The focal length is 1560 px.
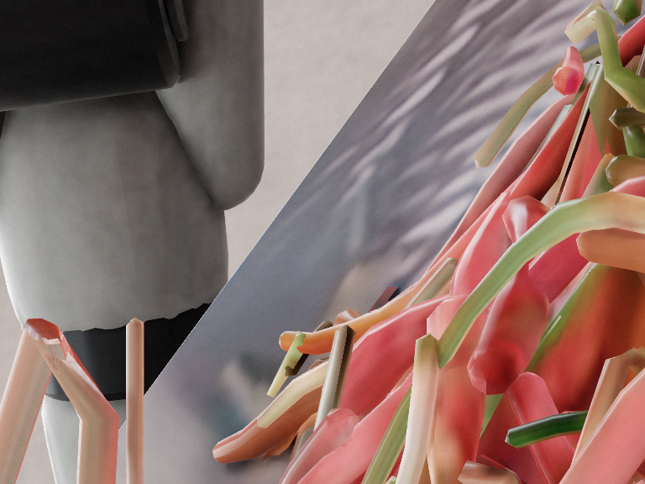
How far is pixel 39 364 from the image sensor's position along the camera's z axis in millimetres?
222

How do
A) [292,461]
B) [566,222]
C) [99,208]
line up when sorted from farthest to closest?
[99,208], [292,461], [566,222]

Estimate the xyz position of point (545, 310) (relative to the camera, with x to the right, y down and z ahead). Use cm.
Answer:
(3.2, 1.0, 22.4)

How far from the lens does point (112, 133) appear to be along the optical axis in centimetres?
44.2

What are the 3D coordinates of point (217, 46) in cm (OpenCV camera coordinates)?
(-2.9, -5.4, 43.3)

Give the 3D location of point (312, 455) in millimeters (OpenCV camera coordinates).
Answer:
(-2, 33, 243)

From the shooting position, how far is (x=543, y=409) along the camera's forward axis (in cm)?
21.2

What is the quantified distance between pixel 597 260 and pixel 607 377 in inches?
0.91

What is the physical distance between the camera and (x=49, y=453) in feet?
1.582

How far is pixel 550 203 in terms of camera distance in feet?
0.830

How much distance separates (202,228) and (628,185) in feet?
0.836

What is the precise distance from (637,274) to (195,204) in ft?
0.847

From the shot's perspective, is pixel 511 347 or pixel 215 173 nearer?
pixel 511 347

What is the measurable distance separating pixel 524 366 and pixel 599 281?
0.016m

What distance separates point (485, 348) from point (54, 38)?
21.3 cm

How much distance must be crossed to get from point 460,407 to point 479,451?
0.41 inches

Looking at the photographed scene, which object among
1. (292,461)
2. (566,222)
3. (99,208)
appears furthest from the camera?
(99,208)

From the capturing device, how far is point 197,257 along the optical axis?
1.510ft

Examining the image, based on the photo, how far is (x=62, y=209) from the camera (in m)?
0.445

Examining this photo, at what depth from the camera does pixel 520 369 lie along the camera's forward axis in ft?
0.710

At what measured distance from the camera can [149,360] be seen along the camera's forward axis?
455 mm

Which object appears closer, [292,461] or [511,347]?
[511,347]
